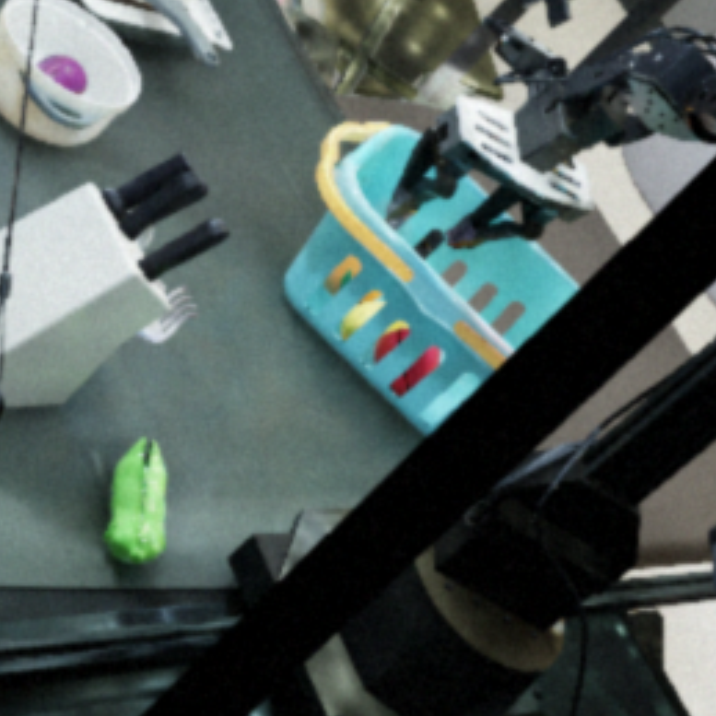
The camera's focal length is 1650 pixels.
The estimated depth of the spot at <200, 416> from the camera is 1140mm.
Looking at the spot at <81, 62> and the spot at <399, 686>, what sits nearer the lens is the spot at <399, 686>.
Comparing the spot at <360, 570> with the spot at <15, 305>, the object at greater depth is the spot at <15, 305>.
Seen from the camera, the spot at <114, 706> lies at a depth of 933mm.
